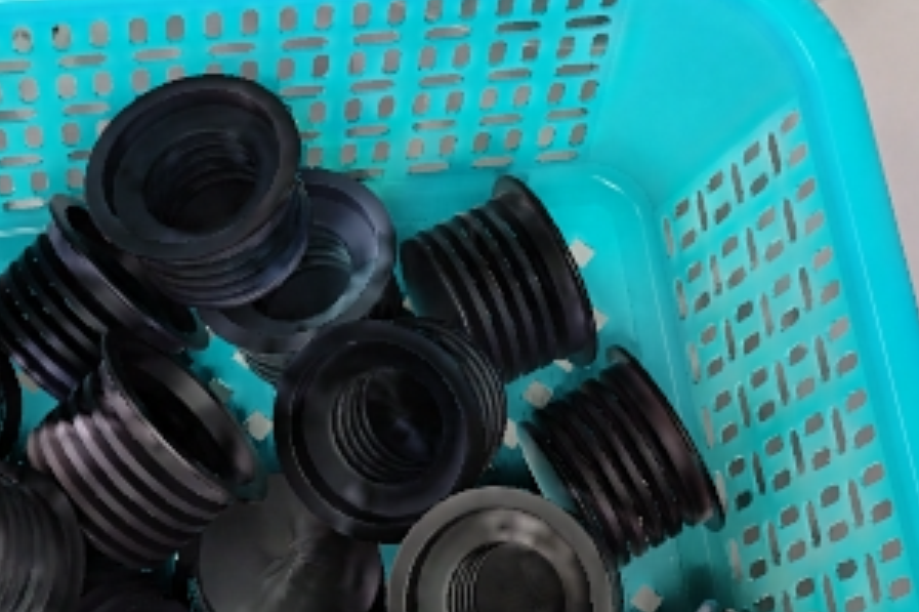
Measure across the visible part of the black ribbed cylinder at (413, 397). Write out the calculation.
Physical size ~ 4.1 cm
Edge pixels: (292, 489), (482, 346)
Size in the image = sqrt((482 - 292)**2 + (489 - 346)**2) = 238 px
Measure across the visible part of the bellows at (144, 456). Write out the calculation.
Physical size ~ 3.2 cm
Edge pixels: (86, 377), (200, 531)
Size in the image = sqrt((200 - 86)**2 + (531 - 377)**2) = 192 px
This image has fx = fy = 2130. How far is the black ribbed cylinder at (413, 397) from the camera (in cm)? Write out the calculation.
Distance from the camera = focal length * physical size / size in the image = 2130 * 4.1 / 238 = 36.7 cm
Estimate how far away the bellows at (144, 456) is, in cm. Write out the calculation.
Distance from the camera = focal length * physical size / size in the image = 2130 * 3.2 / 192 = 35.5 cm
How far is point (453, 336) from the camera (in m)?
0.367
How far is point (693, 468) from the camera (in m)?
0.367
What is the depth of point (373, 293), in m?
0.370
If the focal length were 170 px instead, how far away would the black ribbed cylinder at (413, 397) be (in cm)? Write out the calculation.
Distance from the camera = focal length * physical size / size in the image = 170 * 4.1 / 238 = 2.9 cm
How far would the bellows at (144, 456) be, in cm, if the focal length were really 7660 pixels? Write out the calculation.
Distance from the camera = focal length * physical size / size in the image = 7660 * 3.2 / 192 = 127.7 cm
